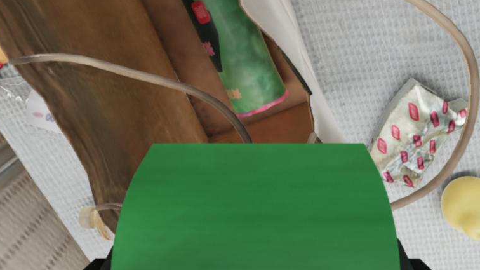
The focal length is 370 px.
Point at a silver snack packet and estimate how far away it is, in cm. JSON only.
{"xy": [401, 140], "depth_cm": 47.5}
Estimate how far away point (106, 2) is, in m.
0.328
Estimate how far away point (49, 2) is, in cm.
23.5
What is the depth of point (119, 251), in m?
0.081
